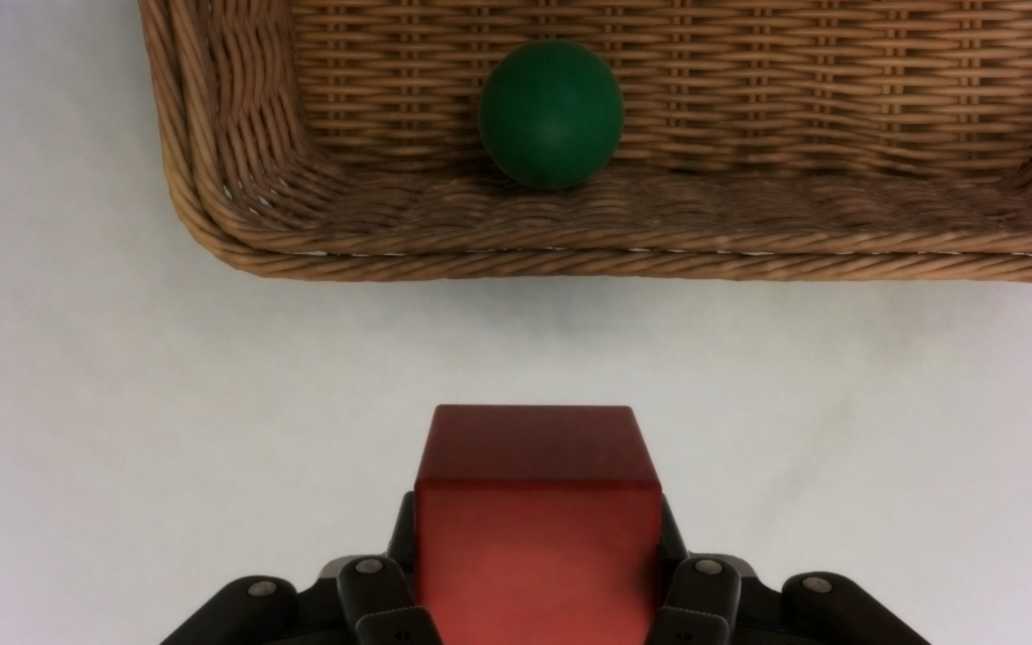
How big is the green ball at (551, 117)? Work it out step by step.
Actual size: about 4.3 cm
Edge pixels: (551, 39), (551, 189)
Size in pixels = 189 - 39 = 150 px
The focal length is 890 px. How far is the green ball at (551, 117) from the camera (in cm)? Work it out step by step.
Depth = focal length * actual size / size in pixels = 890 * 4.3 / 150 = 25.5 cm
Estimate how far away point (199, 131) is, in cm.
24.0
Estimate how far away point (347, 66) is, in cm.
29.2
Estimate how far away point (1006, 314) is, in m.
0.314
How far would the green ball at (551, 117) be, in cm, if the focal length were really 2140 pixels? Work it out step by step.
Depth = focal length * actual size / size in pixels = 2140 * 4.3 / 150 = 61.3 cm
